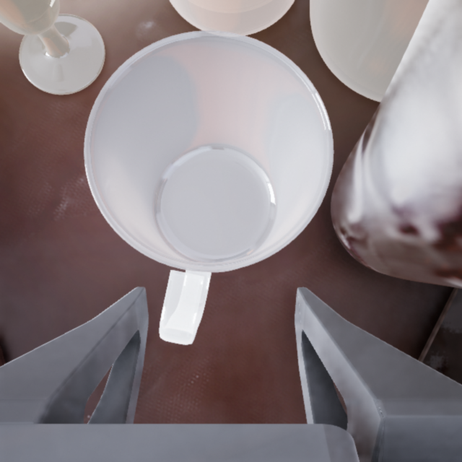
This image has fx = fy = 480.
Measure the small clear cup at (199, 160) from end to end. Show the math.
Real size ≈ 7.1 cm
Edge pixels: (122, 238), (295, 63)
Size in the image = √((295 − 122)² + (238 − 63)²) = 246 px
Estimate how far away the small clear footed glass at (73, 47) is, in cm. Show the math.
Real size ≈ 4.1 cm
Edge pixels: (20, 47), (104, 47)
Size in the image = 104 − 20 = 84 px
Depth = focal length × real size / size in the image = 480 × 4.1 / 84 = 23.4 cm
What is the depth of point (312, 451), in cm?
7.3
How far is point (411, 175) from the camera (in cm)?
9.6
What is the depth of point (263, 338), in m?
0.219
